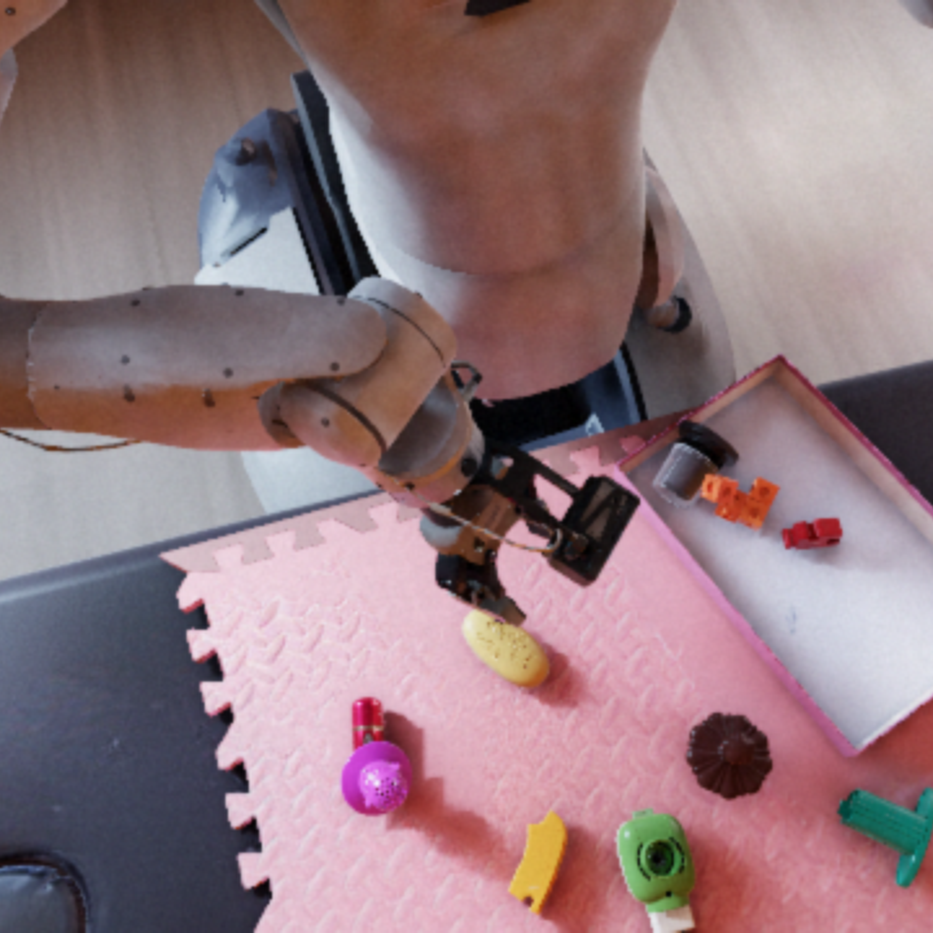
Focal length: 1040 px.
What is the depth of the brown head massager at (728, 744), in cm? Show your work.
Real size ≈ 6.5 cm
Edge pixels: (728, 713), (728, 800)
Apparent size = 800 - 713 = 87 px
Depth = focal length · real size / apparent size = 1040 · 6.5 / 87 = 77.7 cm
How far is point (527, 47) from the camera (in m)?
0.562
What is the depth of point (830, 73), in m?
1.822
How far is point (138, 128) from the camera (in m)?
1.809
